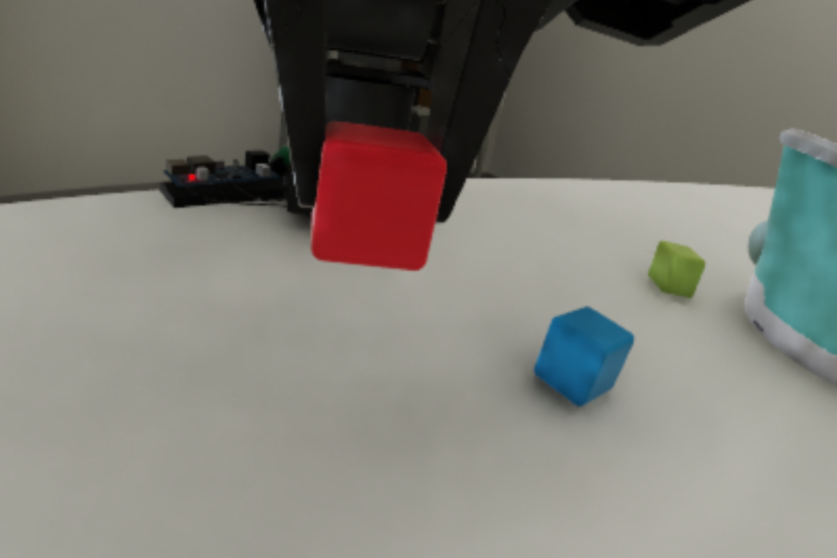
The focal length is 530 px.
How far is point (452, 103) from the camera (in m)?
0.107
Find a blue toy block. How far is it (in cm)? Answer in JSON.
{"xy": [567, 357], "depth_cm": 17.8}
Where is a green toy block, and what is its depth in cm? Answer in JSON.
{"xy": [676, 267], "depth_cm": 27.9}
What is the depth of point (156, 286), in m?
0.214
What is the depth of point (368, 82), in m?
0.259
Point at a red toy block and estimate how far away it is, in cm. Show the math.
Pixel: (374, 189)
Opposite edges: (316, 189), (438, 206)
Span in the image = sqrt((438 - 316)**2 + (206 - 189)**2) = 123 px
Physical span ~ 2.5 cm
Depth = focal length * physical span / span in the image = 530 * 2.5 / 123 = 10.8 cm
